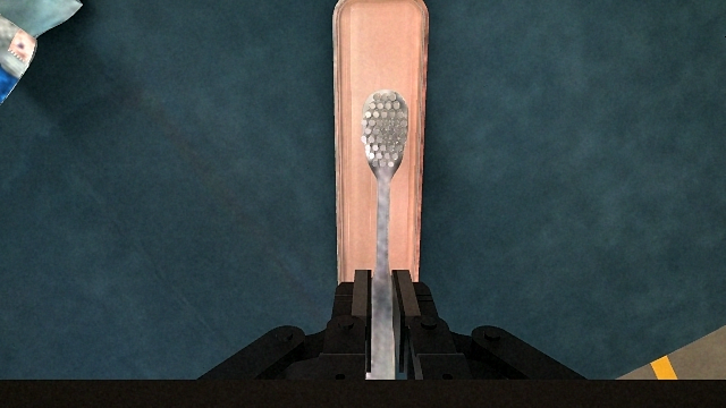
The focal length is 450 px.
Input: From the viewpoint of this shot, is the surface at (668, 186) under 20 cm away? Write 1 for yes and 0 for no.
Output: 0
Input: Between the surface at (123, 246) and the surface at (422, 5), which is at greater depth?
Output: As for the surface at (123, 246) and the surface at (422, 5), the farther away is the surface at (123, 246).
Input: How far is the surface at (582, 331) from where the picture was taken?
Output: In camera coordinates, the surface at (582, 331) has a depth of 30.9 cm.
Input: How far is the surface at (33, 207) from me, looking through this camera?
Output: From the look of it, the surface at (33, 207) is 28.0 cm from the camera.
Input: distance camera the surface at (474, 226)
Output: The photo places the surface at (474, 226) at a depth of 28.5 cm.
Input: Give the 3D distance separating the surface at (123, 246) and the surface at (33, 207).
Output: The segment joining the surface at (123, 246) and the surface at (33, 207) has a length of 5.7 cm.
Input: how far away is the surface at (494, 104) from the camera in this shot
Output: From where the picture was taken, the surface at (494, 104) is about 26.2 cm away.
